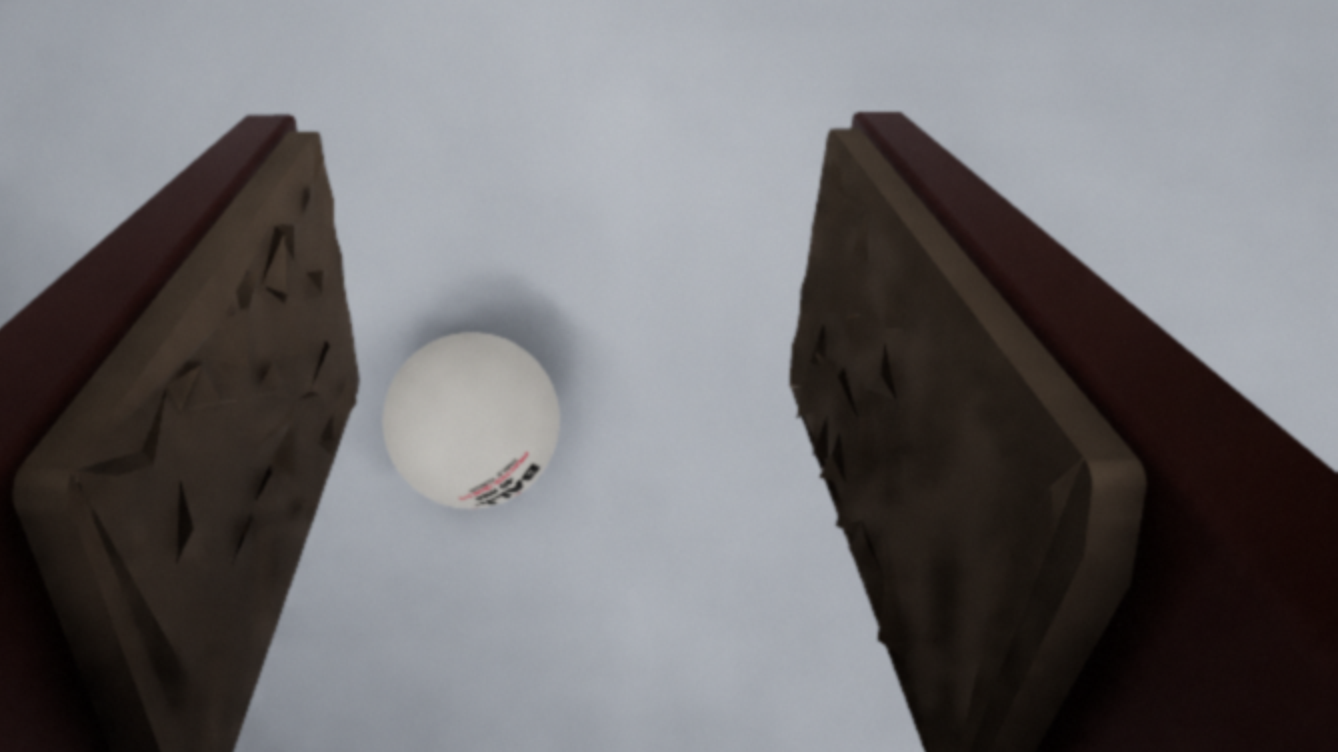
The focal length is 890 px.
(1) Not the length, the width: how wide is the white ping pong ball at (493,427)?
Solution: 3.9 centimetres, roughly.
